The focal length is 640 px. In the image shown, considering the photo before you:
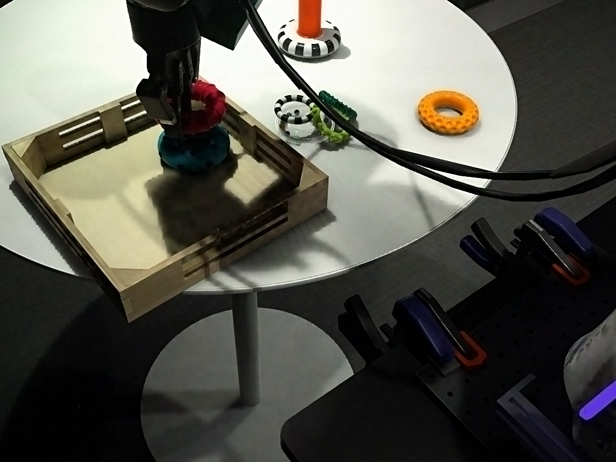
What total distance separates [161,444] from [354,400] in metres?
1.18

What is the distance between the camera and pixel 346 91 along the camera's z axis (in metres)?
0.99

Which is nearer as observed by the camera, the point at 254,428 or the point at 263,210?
the point at 263,210

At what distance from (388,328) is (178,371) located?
1.21 meters

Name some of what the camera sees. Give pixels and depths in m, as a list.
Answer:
- orange post (319, 37): 1.045 m
- striped ring (296, 120): 0.883 m
- wooden tray (238, 203): 0.807 m
- light green ring (322, 126): 0.874 m
- dark green ring (325, 95): 0.894 m
- red ring (203, 92): 0.823 m

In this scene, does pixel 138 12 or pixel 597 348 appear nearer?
pixel 597 348

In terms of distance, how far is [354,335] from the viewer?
2.606ft

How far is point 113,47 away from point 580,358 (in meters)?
0.85

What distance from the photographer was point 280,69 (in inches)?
40.35

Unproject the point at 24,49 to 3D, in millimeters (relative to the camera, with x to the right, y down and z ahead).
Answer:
(-466, -299, 1052)

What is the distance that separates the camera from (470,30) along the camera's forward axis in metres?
1.12

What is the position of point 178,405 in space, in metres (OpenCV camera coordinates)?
(-0.353, 0.476, 1.749)

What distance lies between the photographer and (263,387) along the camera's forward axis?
5.887ft

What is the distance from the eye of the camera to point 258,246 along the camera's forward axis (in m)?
0.76

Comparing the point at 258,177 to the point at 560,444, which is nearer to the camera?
the point at 560,444

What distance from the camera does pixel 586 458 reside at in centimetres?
57.7

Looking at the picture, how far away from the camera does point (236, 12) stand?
2.107ft

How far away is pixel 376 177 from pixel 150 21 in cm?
35.0
